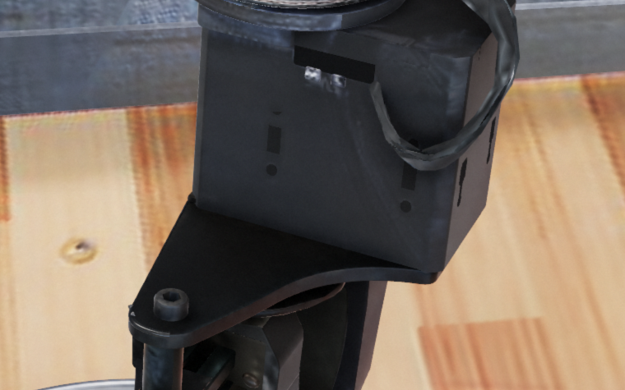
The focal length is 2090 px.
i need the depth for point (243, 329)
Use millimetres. 357mm
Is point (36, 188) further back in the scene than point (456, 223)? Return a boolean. true
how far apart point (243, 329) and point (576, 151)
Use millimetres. 203mm
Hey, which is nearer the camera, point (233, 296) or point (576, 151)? point (233, 296)
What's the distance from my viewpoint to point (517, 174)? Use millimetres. 533mm
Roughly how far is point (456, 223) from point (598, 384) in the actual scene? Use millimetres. 135mm
